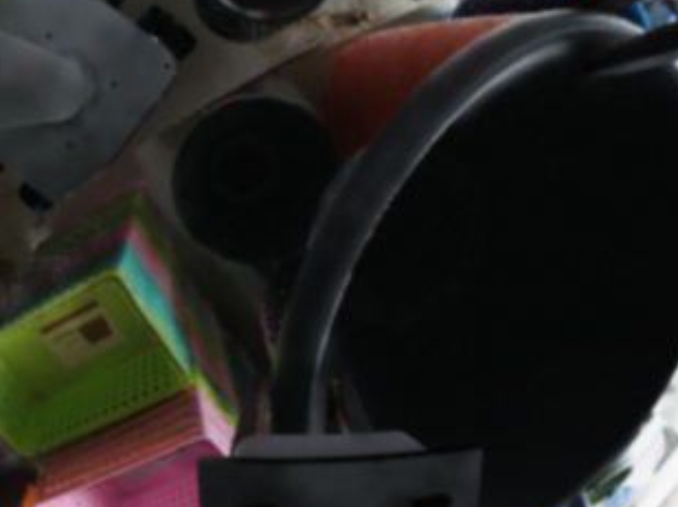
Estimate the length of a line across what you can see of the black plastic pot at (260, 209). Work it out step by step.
True span ~ 29.5 cm
Edges: (217, 256), (285, 99)
Apparent span = sqrt((285 - 217)**2 + (256 - 99)**2) = 171 px
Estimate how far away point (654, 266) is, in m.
0.214
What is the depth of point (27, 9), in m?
0.804
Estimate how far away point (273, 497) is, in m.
0.034
